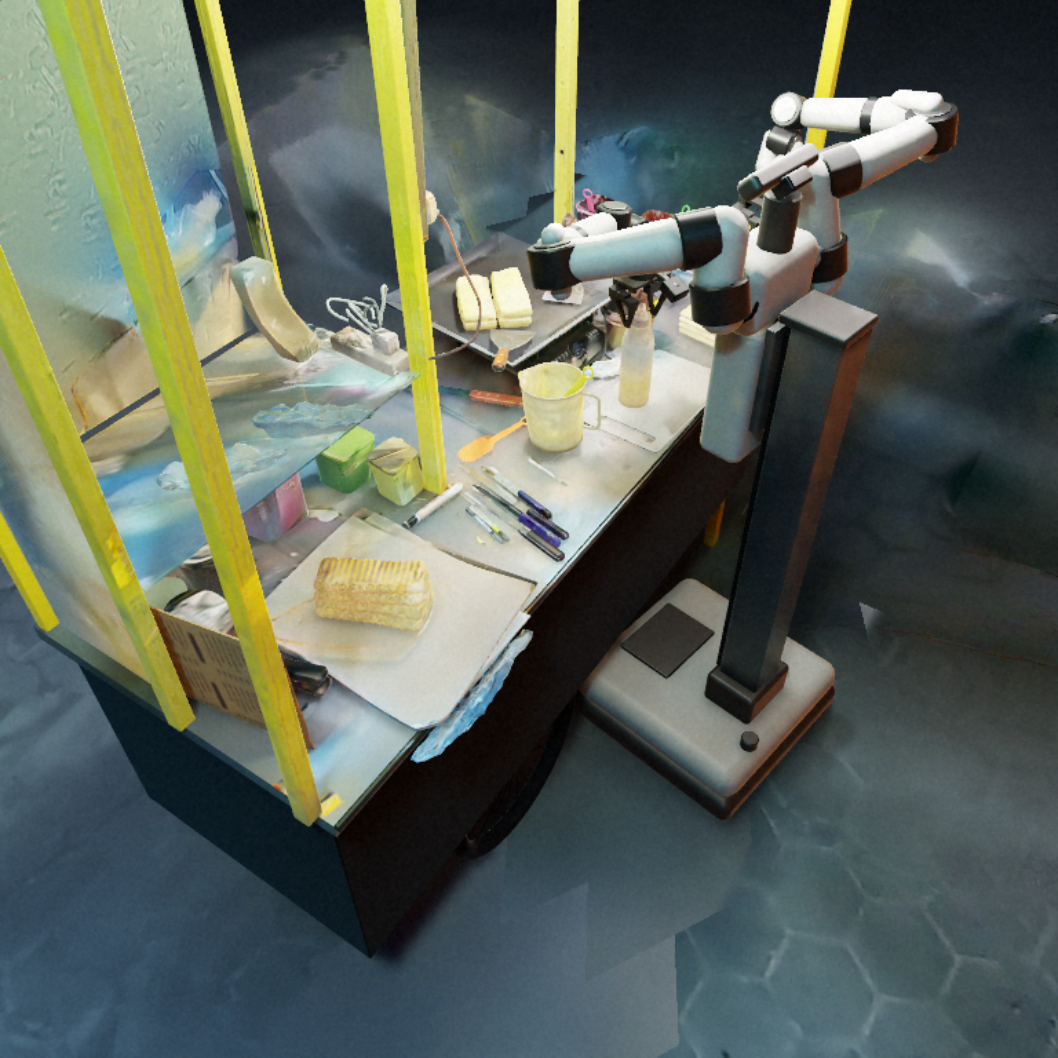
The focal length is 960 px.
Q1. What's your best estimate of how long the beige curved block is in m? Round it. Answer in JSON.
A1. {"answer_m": 0.2}

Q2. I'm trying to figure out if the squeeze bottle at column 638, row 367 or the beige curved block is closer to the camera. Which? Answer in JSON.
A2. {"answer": "beige curved block"}

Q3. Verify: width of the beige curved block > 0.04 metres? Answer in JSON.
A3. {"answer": true}

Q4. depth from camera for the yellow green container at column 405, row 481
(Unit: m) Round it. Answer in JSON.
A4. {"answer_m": 1.8}

